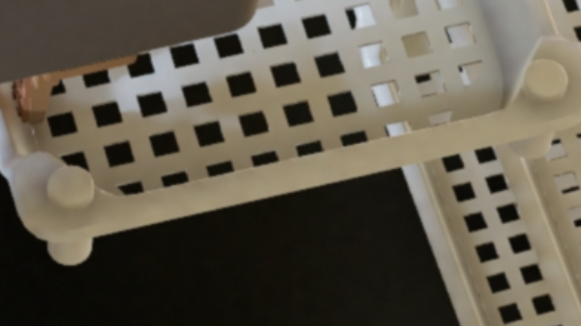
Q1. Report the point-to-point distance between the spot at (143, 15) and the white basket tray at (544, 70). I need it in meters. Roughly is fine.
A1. 0.13

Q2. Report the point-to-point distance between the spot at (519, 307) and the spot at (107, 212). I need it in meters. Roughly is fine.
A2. 0.43

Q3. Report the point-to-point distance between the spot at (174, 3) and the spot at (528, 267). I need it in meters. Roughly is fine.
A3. 0.53

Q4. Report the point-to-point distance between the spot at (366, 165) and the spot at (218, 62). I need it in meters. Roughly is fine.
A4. 0.08

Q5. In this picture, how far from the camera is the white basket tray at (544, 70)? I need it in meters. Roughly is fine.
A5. 1.09

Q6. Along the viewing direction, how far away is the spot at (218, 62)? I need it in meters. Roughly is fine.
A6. 1.13

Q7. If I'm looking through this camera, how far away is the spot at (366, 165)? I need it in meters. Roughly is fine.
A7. 1.08

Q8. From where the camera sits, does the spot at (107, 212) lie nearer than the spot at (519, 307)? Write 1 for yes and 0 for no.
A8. 1

